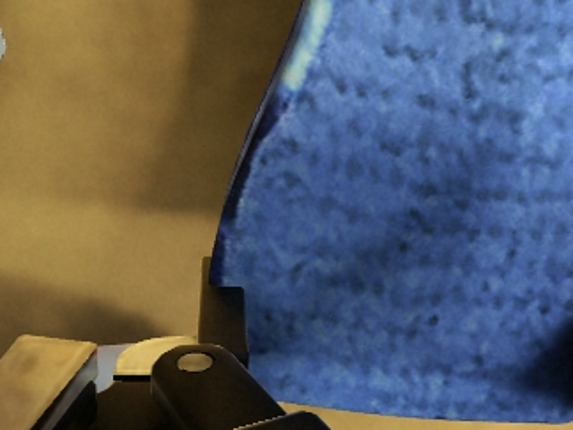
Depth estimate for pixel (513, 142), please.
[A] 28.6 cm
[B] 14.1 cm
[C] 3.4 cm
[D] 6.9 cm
B
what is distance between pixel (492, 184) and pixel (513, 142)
0.7 cm.
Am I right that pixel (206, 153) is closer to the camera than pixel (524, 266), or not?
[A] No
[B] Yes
A
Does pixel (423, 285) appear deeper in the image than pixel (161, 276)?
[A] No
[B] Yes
A
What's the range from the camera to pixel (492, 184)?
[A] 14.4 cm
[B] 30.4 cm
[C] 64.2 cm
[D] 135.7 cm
A
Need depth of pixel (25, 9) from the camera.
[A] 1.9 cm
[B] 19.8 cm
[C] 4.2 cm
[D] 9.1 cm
B
